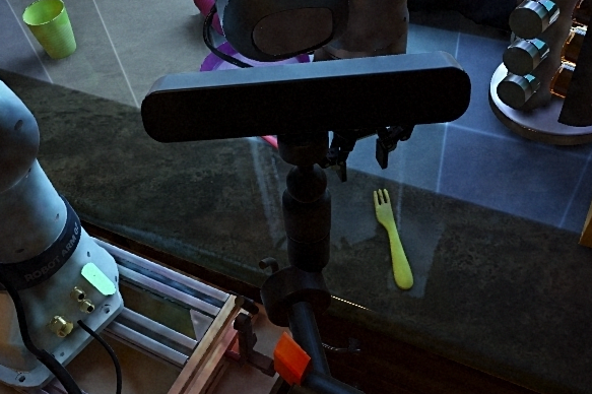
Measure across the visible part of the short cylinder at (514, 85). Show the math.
Actual size: about 4.2 cm
Edge pixels: (505, 76), (528, 99)
Size in pixels = sqrt((528 - 505)^2 + (99 - 76)^2) = 33 px
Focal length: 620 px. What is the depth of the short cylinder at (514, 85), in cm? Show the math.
Depth = focal length * actual size / size in pixels = 620 * 4.2 / 33 = 78.9 cm
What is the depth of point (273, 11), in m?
0.517
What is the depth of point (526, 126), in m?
0.854
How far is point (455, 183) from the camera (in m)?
0.853
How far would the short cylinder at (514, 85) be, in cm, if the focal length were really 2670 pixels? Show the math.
Depth = focal length * actual size / size in pixels = 2670 * 4.2 / 33 = 339.8 cm
